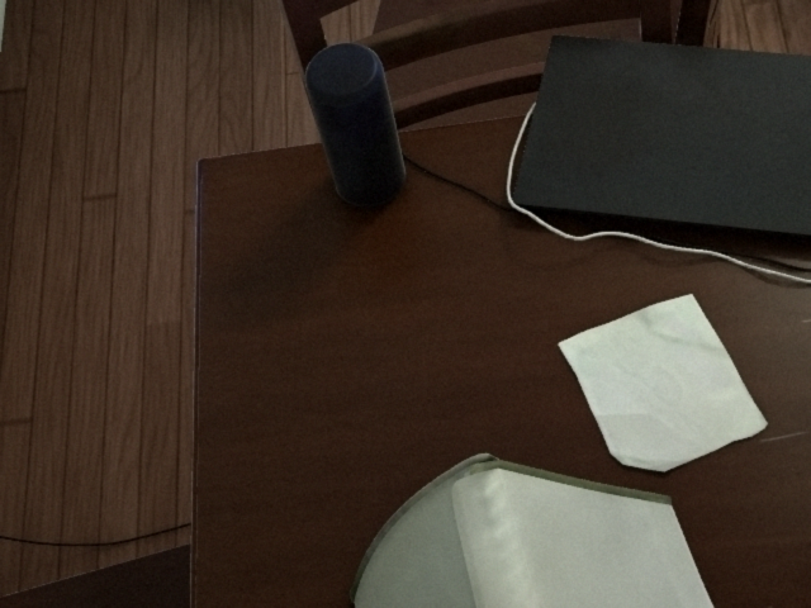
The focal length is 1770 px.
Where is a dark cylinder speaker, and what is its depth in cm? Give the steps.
Pixel: (368, 142)
Edges: (319, 135), (393, 114)
Size in pixels = sqrt((393 - 319)^2 + (135 - 114)^2) = 77 px
Physical size: about 7.8 cm
Depth = focal length * physical size / size in pixels = 1770 * 7.8 / 77 = 179.3 cm
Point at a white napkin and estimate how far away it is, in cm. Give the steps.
Pixel: (678, 405)
Edges: (595, 418), (728, 354)
Size in pixels = sqrt((728 - 595)^2 + (418 - 354)^2) = 148 px
Physical size: about 14.4 cm
Depth = focal length * physical size / size in pixels = 1770 * 14.4 / 148 = 172.2 cm
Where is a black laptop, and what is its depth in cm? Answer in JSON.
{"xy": [627, 156], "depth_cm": 182.7}
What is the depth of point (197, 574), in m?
1.655
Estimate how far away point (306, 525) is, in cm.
166.8
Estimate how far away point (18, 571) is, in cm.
255.2
